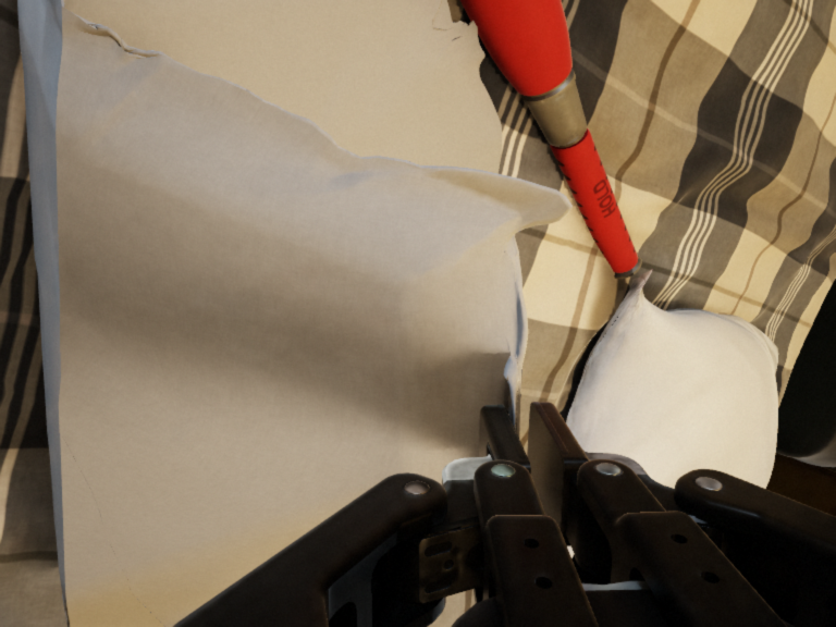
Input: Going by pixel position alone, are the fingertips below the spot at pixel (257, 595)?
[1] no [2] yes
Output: [1]
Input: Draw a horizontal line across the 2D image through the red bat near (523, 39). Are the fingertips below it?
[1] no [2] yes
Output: [2]
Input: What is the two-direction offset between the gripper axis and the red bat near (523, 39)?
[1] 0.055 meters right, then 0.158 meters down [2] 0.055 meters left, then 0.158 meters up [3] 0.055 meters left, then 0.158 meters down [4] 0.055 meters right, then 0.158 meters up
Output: [4]
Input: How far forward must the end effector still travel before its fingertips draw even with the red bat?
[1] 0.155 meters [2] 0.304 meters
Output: [2]
